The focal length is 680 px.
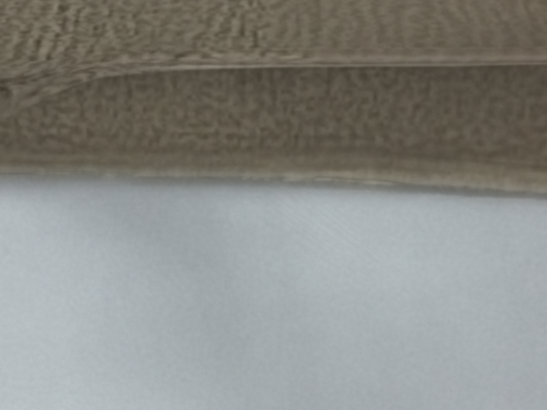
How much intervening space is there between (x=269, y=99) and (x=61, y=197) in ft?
0.313

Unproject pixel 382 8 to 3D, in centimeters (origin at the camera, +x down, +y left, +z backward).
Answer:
(-7.0, -3.9, -25.2)

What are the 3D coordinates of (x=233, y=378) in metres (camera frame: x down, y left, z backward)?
(0.074, 0.017, -0.287)

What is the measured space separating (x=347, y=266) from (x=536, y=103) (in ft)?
0.314

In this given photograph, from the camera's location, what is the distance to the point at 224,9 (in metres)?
0.251

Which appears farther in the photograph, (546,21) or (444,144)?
(444,144)

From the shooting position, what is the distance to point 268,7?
0.826 feet

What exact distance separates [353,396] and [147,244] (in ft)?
0.356

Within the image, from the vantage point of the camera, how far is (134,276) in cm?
28.2

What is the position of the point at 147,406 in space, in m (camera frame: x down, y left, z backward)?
(0.088, 0.055, -0.288)

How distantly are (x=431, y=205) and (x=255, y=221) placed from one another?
0.072 metres

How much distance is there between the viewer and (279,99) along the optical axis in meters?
0.268

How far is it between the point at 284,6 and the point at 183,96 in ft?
0.170

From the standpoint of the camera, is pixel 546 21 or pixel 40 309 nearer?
pixel 546 21

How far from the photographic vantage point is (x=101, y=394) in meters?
0.287

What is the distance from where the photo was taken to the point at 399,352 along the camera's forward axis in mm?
287

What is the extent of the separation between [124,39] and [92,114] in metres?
0.040

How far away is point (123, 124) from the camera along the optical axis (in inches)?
10.62

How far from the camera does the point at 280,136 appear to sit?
0.270 meters

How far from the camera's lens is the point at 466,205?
0.281 m
